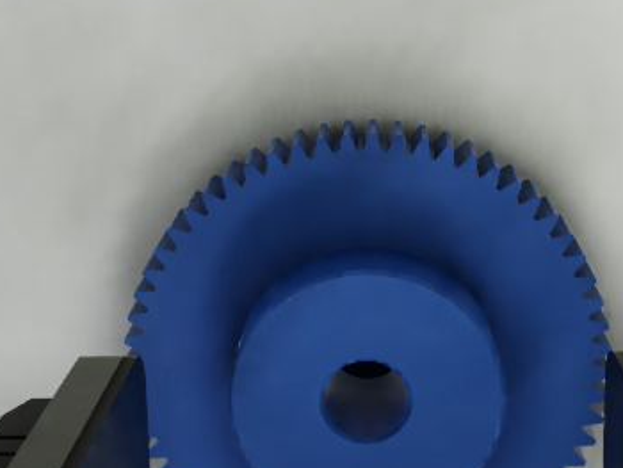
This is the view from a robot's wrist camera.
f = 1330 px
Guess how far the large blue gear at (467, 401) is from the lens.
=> 16.2cm
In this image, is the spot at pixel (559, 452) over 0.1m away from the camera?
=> yes
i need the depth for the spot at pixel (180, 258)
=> 16.9cm
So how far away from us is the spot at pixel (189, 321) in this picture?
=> 17.1cm
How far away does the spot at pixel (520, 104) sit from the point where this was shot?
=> 17.1cm
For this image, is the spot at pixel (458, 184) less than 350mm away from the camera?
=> yes
